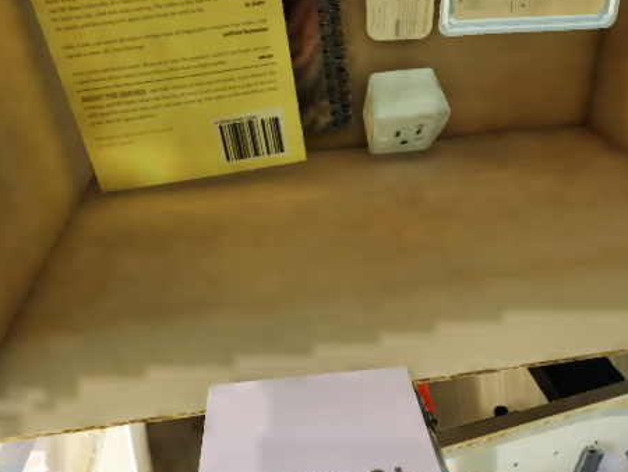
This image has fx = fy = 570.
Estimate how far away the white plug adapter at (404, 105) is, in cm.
40.1
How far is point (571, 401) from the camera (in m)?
0.557
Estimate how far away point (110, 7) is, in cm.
32.4
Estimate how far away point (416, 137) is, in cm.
39.3
